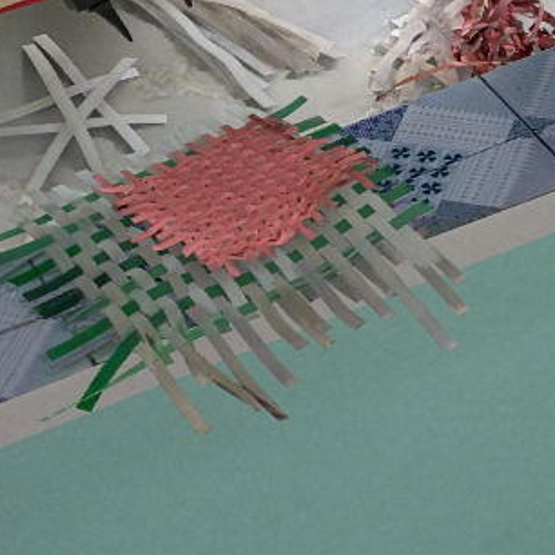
Input: In three-dimensional space, how far apart are the pink woven panel at column 238, row 243 and the surface at column 363, row 236? In feet, please.
Output: Going straight from the pink woven panel at column 238, row 243 to the surface at column 363, row 236 covers 0.5 ft.
Input: From the camera, how far is the pink woven panel at column 238, row 243? In feet, please.
Output: The picture puts the pink woven panel at column 238, row 243 at a depth of 10.2 ft.
Input: what is distance between the greyish-taupe strip at column 225, row 17 and the surface at column 321, row 245
In feet, please.
Output: The surface at column 321, row 245 lies at a distance from the greyish-taupe strip at column 225, row 17 of about 2.2 ft.
